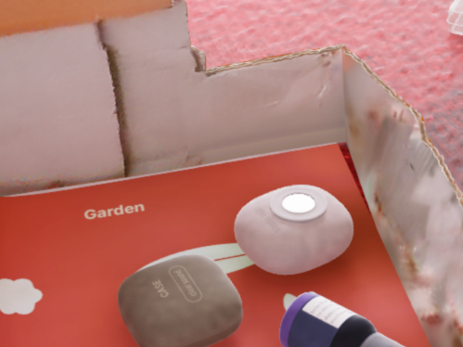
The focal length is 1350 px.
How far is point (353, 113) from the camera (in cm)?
71.5
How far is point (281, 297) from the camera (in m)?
0.63
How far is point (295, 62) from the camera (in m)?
0.71
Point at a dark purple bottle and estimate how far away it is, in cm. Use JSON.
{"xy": [340, 329], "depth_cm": 57.1}
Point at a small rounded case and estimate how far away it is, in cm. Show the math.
Location: (163, 321)
Edges: (127, 326), (232, 284)
Size in the image = sqrt((232 - 127)^2 + (326 - 284)^2) = 113 px
True size ≈ 5.0 cm
Depth = focal length * true size / size in the image = 1350 * 5.0 / 113 = 59.7 cm
